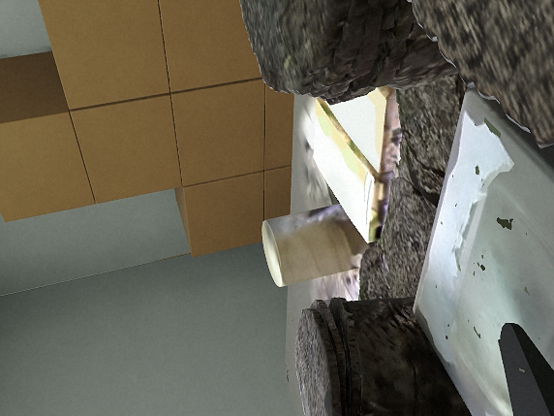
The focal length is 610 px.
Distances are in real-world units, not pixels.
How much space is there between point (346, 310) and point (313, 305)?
77 millimetres

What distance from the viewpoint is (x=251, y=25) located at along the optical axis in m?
0.43

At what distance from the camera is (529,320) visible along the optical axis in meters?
0.52

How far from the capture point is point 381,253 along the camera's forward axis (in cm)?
116.2

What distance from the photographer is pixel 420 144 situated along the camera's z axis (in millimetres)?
899

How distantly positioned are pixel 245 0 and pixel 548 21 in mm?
330

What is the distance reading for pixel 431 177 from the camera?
3.128ft

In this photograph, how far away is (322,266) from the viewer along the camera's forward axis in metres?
1.35

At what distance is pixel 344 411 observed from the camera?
0.69 metres

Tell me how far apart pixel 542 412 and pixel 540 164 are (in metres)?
0.41

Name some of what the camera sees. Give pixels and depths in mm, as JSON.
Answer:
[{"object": "dark disc", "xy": [340, 352], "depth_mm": 711}, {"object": "dark brown cylinder", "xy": [404, 373], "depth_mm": 704}]

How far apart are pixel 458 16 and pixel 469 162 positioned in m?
0.40

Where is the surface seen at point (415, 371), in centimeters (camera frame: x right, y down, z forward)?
(15.9, 18.8, 70.7)

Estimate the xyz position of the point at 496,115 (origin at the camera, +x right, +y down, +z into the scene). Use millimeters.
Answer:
(180, -75, 504)

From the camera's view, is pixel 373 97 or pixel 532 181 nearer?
pixel 532 181

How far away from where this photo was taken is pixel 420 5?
0.19 metres

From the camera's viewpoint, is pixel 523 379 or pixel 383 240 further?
pixel 383 240

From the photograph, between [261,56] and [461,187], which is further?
[461,187]
